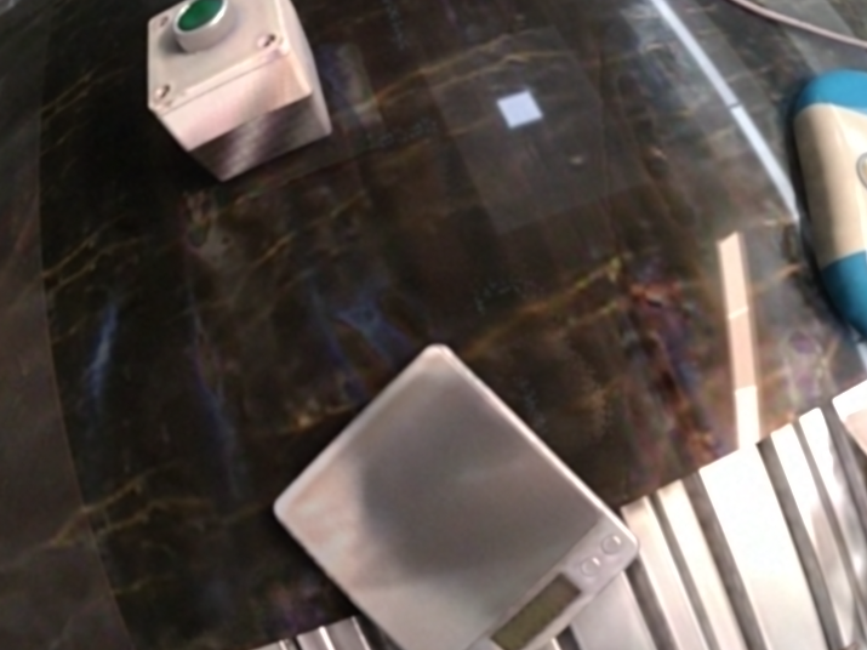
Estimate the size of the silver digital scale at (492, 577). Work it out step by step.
True span ≈ 12.4 cm
Edge pixels: (349, 423), (558, 633)
Span in the image = √((558 - 349)² + (633 - 423)²) = 296 px
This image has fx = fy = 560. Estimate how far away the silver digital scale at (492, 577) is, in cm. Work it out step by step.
Depth = focal length × true span / span in the image = 560 × 12.4 / 296 = 23.5 cm
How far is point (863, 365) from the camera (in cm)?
24.8
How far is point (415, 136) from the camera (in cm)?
26.3
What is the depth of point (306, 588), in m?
0.234
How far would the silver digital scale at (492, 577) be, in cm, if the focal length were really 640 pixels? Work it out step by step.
Depth = focal length × true span / span in the image = 640 × 12.4 / 296 = 26.8 cm
